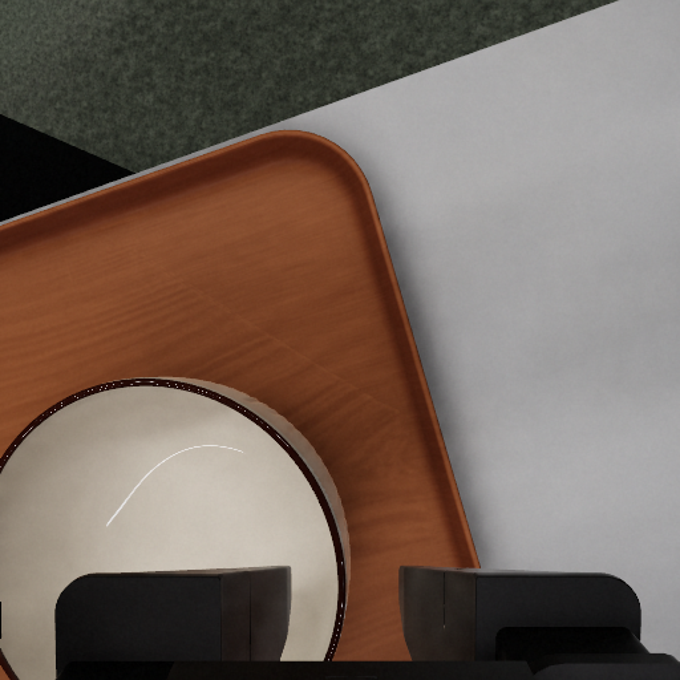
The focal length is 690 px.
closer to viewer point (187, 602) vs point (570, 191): Point (187, 602)
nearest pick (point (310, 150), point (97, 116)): Point (310, 150)
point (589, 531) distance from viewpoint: 25 centimeters
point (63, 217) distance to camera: 26 centimeters
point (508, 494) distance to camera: 25 centimeters
